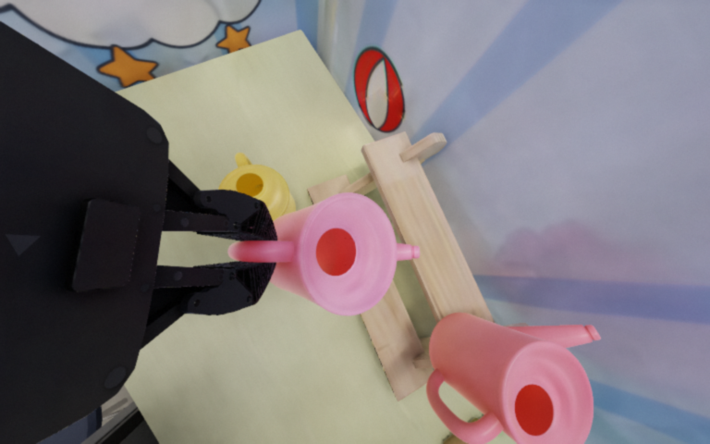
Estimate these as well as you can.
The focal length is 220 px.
Give the depth of the coral pink watering can at (510, 394) relative to the camera.

I'd estimate 0.187m.

checking depth order, the spot at pixel (332, 109) or the light pink watering can at (331, 265) nearer the camera?

The light pink watering can at (331, 265) is closer to the camera.

Depth order question: does the spot at pixel (200, 439) come after the spot at pixel (385, 289) going away from the camera? True or false?

true

Not the pixel distance, the real one: how far is the coral pink watering can at (510, 394) from the light pink watering can at (331, 265)?

roughly 0.215m

How far is the spot at pixel (332, 109) located from the spot at pixel (22, 323)?

Straight line: 0.510m.

Find the distance between the spot at pixel (471, 366) and the camera.

Looks like 0.224m.

Depth estimate for the spot at pixel (22, 323), please.

Depth: 0.041m.

How far away does the spot at pixel (400, 234) sit from the point where this was shot?

Looks like 0.321m.

